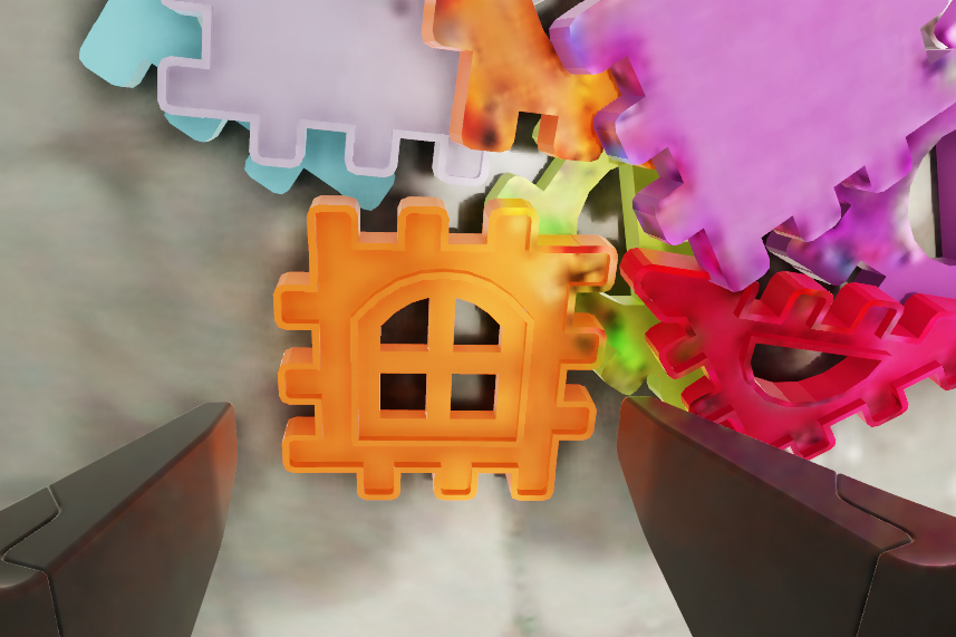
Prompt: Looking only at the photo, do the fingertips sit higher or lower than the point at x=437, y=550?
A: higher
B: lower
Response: A

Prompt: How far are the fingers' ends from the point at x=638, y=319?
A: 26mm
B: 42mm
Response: B

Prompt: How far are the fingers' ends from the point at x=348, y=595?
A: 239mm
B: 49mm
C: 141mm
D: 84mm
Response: B

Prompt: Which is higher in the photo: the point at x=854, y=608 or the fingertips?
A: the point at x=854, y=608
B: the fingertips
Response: B

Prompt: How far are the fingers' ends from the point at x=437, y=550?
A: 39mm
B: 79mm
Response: A

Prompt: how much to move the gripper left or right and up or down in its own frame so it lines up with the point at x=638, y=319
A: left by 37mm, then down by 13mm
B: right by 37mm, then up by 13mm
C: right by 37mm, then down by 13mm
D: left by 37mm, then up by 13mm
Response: B

